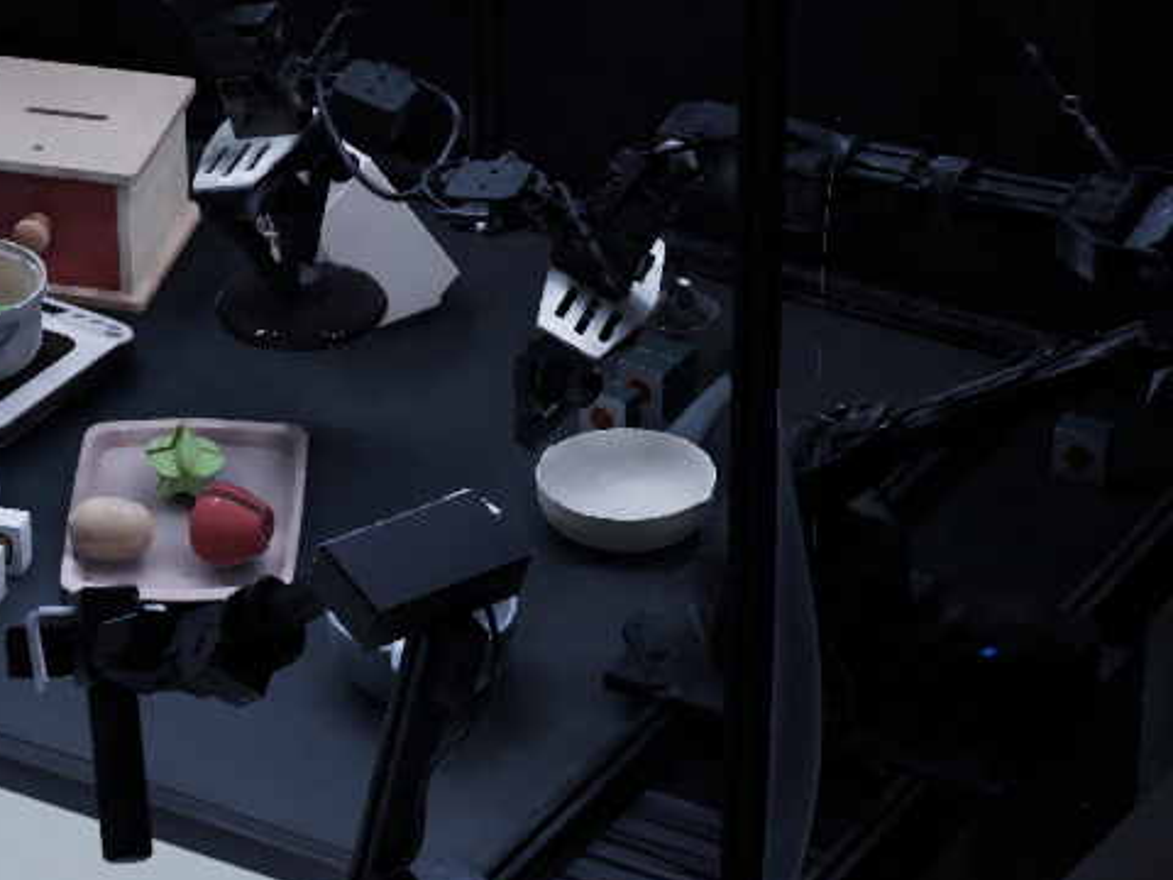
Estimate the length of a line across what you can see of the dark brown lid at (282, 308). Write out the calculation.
Actual span ≈ 11.4 cm
Opposite edges: (215, 317), (388, 296)
Apparent span = √((388 − 215)² + (317 − 296)²) = 174 px
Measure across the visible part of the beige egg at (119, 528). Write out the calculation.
Actual span ≈ 5.5 cm
Opposite edges: (68, 528), (153, 528)
Apparent span = 153 − 68 = 85 px
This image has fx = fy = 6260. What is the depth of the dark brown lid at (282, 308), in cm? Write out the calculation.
Distance = focal length × actual span ÷ apparent span = 6260 × 11.4 ÷ 174 = 410.1 cm
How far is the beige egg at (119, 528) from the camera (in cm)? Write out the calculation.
Distance = focal length × actual span ÷ apparent span = 6260 × 5.5 ÷ 85 = 405.1 cm
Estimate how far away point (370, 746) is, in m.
3.84
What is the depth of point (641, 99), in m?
4.32
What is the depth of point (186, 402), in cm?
420.4
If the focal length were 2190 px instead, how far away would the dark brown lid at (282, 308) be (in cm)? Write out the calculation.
Distance = focal length × actual span ÷ apparent span = 2190 × 11.4 ÷ 174 = 143.5 cm
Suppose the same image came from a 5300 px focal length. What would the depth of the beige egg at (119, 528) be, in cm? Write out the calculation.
Distance = focal length × actual span ÷ apparent span = 5300 × 5.5 ÷ 85 = 342.9 cm
